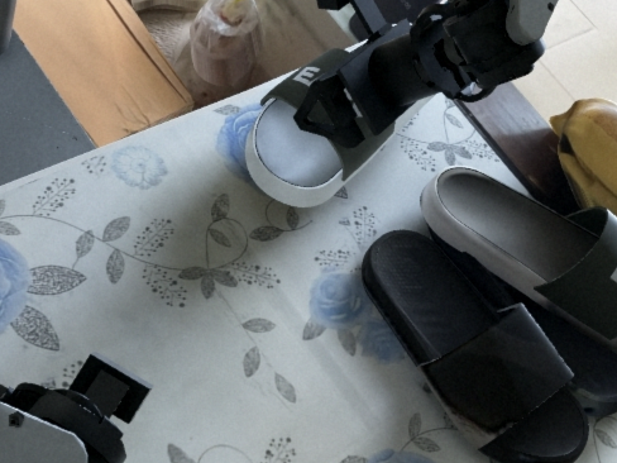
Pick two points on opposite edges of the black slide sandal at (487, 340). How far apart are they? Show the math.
Real size ~ 10.8 cm
Opposite edges: (428, 384), (528, 312)
Apparent size = sqrt((528 - 428)**2 + (384 - 312)**2) = 123 px
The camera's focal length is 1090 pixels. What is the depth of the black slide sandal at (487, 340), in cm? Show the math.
Depth = focal length * real size / apparent size = 1090 * 10.8 / 123 = 95.7 cm
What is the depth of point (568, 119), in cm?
118.4
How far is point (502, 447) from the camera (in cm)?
93.9
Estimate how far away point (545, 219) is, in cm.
109.4
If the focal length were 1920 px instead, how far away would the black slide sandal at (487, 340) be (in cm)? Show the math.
Depth = focal length * real size / apparent size = 1920 * 10.8 / 123 = 168.6 cm
